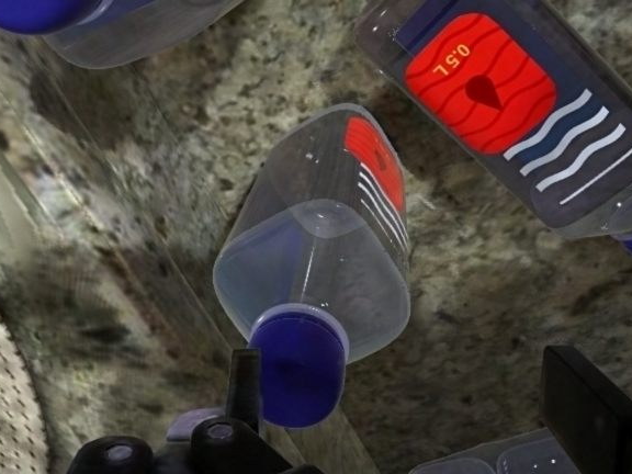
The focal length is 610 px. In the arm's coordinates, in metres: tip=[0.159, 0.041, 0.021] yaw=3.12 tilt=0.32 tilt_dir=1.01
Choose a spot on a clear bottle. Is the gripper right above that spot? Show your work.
Clear bottle: at (305, 200)
Where the gripper would land: (392, 296)
Error right in the picture ≈ -0.032 m
Error up in the picture ≈ 0.026 m
Picture right, in the arm's axes = (cos(yaw), sin(yaw)) = (cos(3.12), sin(3.12)) = (-1.000, 0.022)
Picture up, in the arm's axes = (-sin(yaw), cos(yaw)) = (-0.022, -1.000)
Move = error right · picture right + error up · picture up = -0.032 · (-1.000, 0.022) + 0.026 · (-0.022, -1.000) = (0.031, -0.027) m
Target = tip + move = (0.159, 0.041) + (0.031, -0.027) = (0.190, 0.014) m
Length of the move = √(0.031² + (-0.027)²) = 0.041 m
Lined up (within 0.02 m)? 0.041 ≥ 0.02, so no
